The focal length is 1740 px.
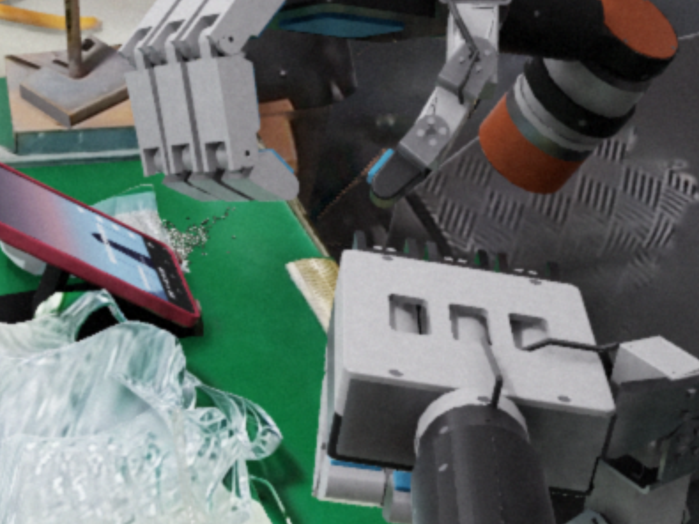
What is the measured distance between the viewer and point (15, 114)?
1221 millimetres

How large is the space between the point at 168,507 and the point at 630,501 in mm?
318

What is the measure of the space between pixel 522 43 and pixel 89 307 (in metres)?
0.297

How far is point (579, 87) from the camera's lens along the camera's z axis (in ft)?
3.568

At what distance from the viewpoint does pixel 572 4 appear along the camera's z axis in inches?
40.76

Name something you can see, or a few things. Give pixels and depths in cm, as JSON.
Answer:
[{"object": "orange handled pliers", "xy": [7, 13], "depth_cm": 136.0}, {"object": "metal stand", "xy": [36, 105], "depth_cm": 122.7}]

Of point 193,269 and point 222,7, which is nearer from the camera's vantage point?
point 222,7

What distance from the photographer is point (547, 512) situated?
0.554m

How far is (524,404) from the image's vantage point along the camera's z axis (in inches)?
24.55

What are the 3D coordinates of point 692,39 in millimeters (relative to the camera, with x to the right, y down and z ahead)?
(409, -265, 2085)

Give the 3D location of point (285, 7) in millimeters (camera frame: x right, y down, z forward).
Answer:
(-34, -134, 926)

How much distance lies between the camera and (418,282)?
2.302 ft

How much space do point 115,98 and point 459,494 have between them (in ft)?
2.412

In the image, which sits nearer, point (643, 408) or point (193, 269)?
point (643, 408)

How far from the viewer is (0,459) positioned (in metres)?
0.928

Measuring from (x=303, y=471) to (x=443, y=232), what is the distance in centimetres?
83.8

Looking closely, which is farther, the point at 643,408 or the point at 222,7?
the point at 222,7

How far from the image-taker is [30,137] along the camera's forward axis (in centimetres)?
121.0
